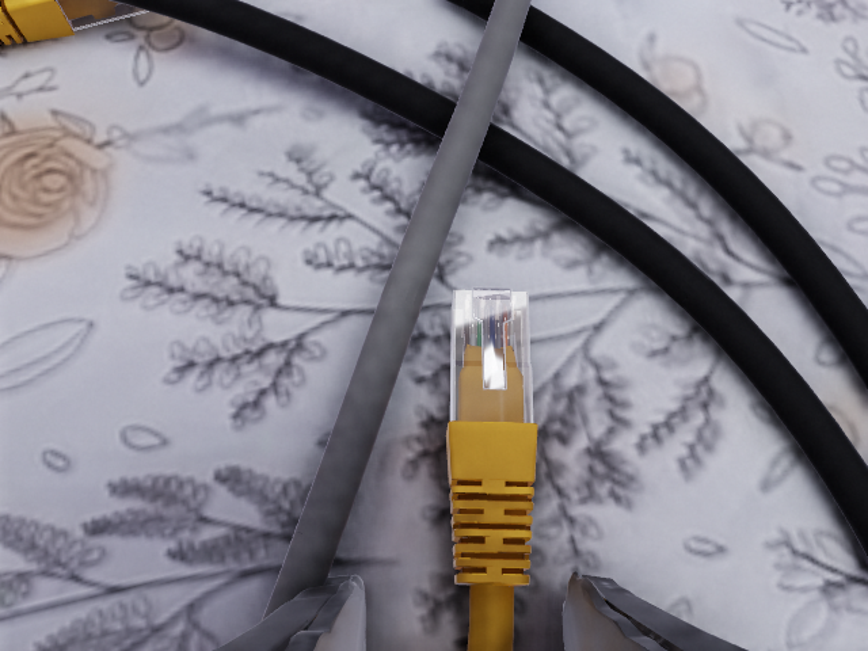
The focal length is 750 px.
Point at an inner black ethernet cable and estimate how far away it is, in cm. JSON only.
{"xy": [629, 244], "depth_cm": 12.2}
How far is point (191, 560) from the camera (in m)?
0.110
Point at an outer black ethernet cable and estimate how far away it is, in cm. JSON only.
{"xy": [735, 185], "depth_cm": 12.7}
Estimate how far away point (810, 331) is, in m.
0.125
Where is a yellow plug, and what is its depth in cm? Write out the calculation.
Location: (506, 442)
Endpoints: (485, 584), (498, 287)
Size in the image = sqrt((498 - 485)**2 + (584 - 287)**2) = 297 px
Real size ~ 4.3 cm
Depth = focal length * real size / size in the image = 750 * 4.3 / 297 = 10.9 cm
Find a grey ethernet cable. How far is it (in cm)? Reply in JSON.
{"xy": [311, 552], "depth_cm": 9.6}
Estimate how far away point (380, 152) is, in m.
0.134
